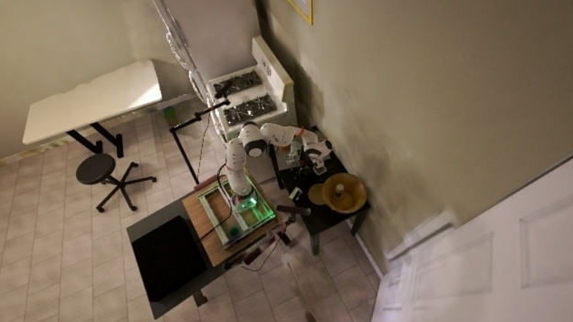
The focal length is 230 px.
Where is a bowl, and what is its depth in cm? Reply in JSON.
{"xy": [350, 193], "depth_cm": 176.4}
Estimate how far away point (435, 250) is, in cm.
112.0
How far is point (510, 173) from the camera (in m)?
0.679
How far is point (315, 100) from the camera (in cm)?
192.6
